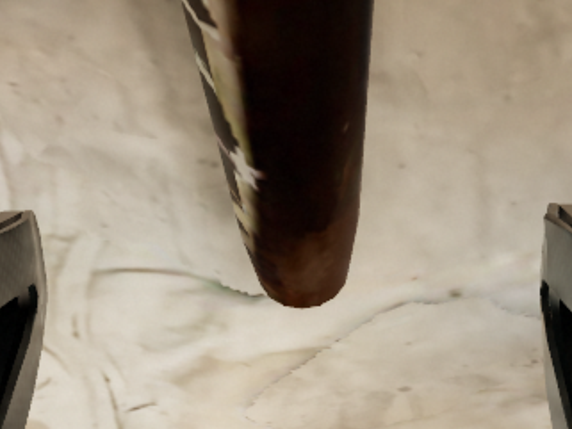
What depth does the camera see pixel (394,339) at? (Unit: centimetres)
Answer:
34.5 centimetres from the camera.
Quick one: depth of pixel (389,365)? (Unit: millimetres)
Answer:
363 millimetres.
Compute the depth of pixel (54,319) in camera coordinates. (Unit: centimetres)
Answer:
Estimated at 35.0 centimetres.
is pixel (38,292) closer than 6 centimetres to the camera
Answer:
No.
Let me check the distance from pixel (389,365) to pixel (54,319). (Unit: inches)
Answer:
Close to 4.2 inches.
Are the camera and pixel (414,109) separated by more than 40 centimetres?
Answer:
No.
